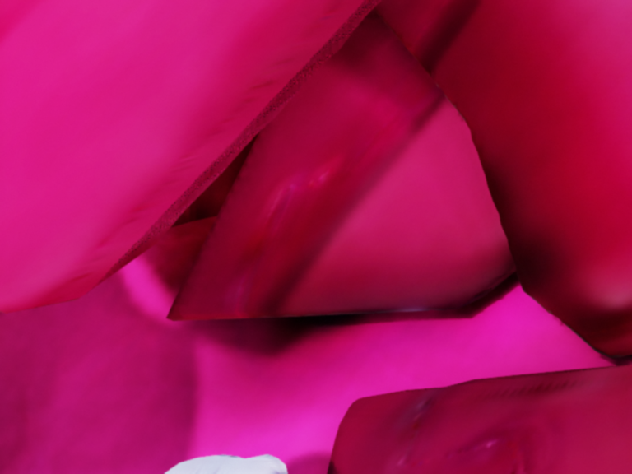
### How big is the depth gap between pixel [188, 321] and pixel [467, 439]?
6.0 cm

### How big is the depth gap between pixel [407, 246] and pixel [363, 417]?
3.6 cm

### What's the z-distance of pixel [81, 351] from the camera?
22.7 cm

